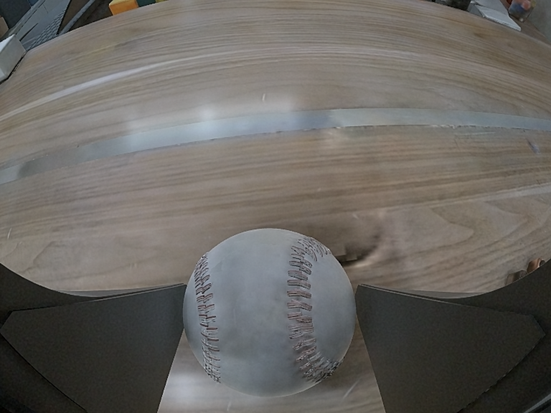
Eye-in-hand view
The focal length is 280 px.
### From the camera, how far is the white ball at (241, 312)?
approximately 8.0 cm

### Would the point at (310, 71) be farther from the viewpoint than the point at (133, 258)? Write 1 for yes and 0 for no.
1

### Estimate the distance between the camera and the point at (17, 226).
approximately 16.7 cm

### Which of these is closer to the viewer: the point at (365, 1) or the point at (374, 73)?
the point at (374, 73)

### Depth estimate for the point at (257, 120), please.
approximately 20.1 cm

